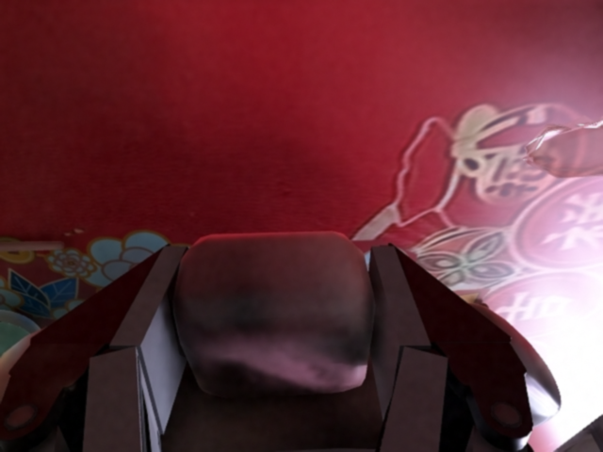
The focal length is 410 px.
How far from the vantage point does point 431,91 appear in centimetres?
15.0

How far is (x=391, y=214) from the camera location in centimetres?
19.2

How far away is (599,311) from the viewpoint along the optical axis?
0.862 ft

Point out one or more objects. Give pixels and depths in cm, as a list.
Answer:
- pink chopstick (42, 246): 18.6 cm

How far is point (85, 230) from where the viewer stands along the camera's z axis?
0.19 metres

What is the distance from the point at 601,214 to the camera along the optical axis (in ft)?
0.66

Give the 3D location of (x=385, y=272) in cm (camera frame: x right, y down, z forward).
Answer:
(2.0, 1.1, 9.9)

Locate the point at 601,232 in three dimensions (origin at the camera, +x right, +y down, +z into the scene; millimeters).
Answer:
(154, 3, 210)

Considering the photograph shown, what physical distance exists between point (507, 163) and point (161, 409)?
161mm

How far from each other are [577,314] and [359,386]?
22.0 cm

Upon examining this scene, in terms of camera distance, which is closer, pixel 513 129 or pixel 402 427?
pixel 402 427

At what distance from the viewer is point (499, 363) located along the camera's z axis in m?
0.07

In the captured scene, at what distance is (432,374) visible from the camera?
0.07 meters

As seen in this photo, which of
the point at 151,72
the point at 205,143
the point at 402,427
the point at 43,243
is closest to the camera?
the point at 402,427

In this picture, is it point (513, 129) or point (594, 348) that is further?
point (594, 348)

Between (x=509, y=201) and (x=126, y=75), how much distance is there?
16.9 centimetres

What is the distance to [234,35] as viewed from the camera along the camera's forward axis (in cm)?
13.2

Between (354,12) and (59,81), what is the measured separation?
10.1 cm
